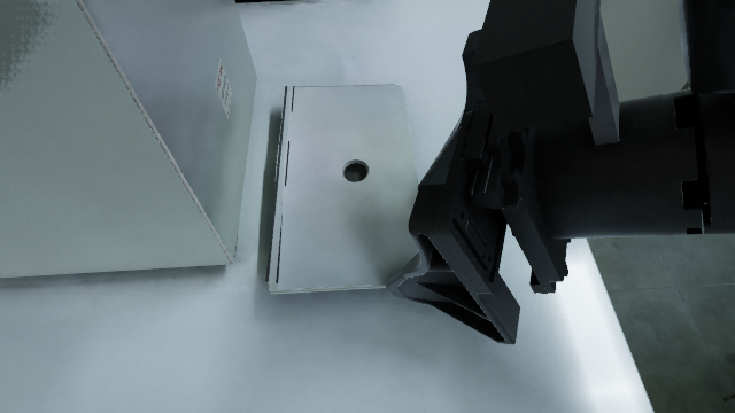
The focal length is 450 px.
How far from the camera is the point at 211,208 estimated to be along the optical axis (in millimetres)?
248

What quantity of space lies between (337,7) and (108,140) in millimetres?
344

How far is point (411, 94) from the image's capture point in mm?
395

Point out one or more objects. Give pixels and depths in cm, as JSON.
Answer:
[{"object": "drip tray", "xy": [278, 201], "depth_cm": 30.3}]

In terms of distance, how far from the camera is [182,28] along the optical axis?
21.9cm

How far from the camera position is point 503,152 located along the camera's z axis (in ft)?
0.56

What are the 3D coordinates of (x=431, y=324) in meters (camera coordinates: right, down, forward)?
(0.040, 0.074, 0.280)

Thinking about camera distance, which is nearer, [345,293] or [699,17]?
[699,17]

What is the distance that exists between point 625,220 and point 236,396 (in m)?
0.22

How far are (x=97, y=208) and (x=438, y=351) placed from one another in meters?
0.20

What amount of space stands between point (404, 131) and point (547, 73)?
0.750 ft

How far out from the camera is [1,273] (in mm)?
278

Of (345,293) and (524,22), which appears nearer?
(524,22)

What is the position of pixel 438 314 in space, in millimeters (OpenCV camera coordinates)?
(45, 69, 283)

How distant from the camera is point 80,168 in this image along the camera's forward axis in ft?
0.65

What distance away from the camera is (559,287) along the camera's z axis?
293mm

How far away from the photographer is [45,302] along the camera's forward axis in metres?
0.29

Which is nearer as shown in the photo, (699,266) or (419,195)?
(419,195)
